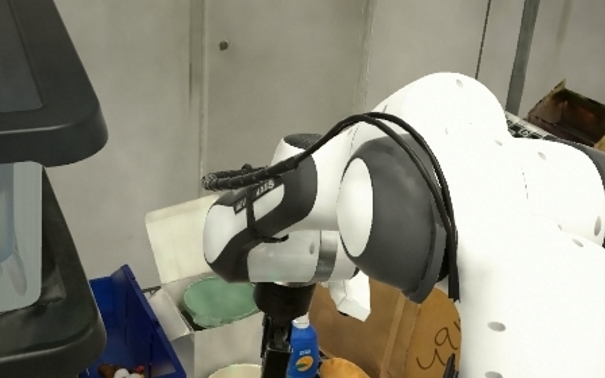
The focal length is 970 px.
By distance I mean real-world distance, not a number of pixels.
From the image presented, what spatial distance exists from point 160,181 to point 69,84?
126.2 centimetres

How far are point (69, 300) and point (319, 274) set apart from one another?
12.89 inches

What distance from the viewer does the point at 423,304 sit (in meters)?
1.412

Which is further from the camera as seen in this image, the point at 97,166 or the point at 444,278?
the point at 97,166

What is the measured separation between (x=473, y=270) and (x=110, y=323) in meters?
1.067

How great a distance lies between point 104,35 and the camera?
2.051m

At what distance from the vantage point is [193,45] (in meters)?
2.163

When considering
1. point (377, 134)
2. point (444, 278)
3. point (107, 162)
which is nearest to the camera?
point (444, 278)

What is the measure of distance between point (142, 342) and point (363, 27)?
1.172 metres

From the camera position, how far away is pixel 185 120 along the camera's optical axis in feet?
7.369

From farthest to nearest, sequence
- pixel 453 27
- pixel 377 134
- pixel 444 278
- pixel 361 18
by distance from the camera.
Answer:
pixel 361 18 > pixel 453 27 > pixel 377 134 > pixel 444 278

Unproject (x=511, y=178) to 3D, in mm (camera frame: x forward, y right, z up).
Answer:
(648, 138, 7)

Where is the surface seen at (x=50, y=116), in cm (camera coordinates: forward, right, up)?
(96.9, -25.4, 7.3)

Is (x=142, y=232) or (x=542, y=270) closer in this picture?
(x=542, y=270)

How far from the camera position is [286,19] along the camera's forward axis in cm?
224.7

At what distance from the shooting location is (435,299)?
4.652 feet

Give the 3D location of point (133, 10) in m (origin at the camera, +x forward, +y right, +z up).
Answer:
(2.054, -0.360, 0.380)

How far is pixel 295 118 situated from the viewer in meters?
2.392

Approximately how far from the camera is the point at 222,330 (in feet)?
4.582

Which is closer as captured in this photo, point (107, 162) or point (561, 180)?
point (561, 180)

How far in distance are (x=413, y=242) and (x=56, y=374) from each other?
0.617 meters

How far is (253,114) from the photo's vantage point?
7.635ft

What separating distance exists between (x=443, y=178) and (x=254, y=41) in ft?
5.476
